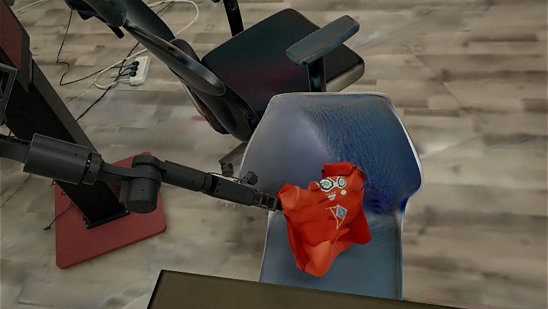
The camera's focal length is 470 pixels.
How far does the spot at x=382, y=274 lie from the point of view of this shot?
1.27 m
The white power strip at x=138, y=77 is how far from the camera?
2.63 m
What depth does the camera see the red printed shirt at x=317, y=214 at?
1.09 m
Let me know the depth of the spot at x=357, y=204.
1.15 m
